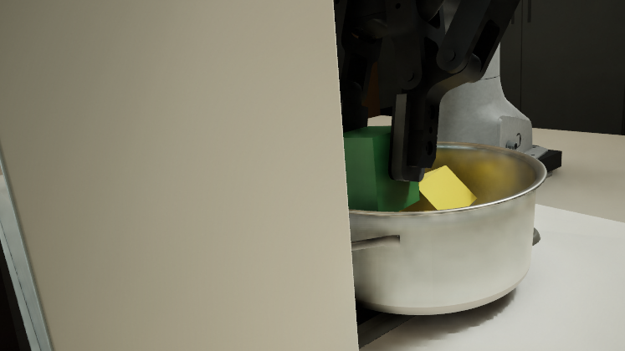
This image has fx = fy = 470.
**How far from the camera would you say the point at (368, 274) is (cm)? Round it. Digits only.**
20

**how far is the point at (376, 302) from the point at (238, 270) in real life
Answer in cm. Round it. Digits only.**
8

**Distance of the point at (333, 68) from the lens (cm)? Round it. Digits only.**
15

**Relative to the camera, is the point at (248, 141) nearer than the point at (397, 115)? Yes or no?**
Yes.

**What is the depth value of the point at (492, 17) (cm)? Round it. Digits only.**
19

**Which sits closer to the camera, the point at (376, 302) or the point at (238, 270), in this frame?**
point at (238, 270)

